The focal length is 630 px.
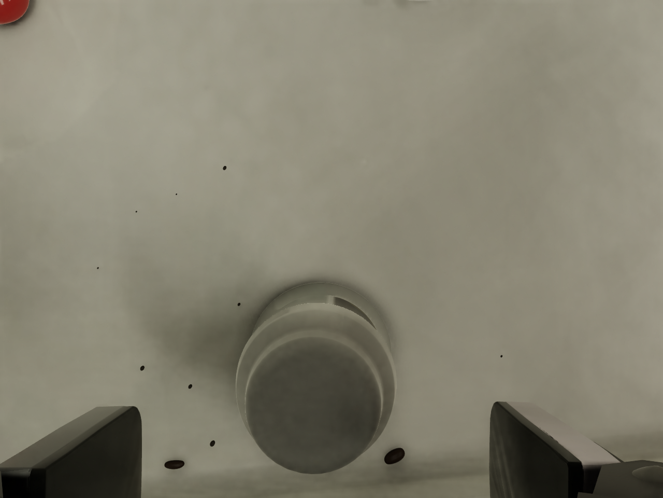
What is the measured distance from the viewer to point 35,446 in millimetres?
85

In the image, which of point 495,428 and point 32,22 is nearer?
point 495,428

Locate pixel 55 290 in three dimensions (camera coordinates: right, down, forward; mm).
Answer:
(-87, 13, 199)

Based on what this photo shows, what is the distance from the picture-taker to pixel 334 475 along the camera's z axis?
0.196 metres

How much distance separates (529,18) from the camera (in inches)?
7.78

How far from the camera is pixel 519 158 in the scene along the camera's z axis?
7.78 inches

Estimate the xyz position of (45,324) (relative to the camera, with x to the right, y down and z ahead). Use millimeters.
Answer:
(-90, 24, 199)

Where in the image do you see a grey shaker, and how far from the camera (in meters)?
(299, 415), 0.126 meters

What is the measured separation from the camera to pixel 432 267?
198 mm

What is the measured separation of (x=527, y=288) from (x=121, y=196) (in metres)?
0.131

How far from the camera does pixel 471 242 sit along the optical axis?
19.8 cm

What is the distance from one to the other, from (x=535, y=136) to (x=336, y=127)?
63 millimetres

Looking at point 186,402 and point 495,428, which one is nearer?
point 495,428

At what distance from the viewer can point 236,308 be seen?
19.8 centimetres

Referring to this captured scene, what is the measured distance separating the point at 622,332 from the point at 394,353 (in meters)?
0.072

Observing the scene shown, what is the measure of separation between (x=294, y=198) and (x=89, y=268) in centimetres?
6.9

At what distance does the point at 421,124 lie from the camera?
0.649ft
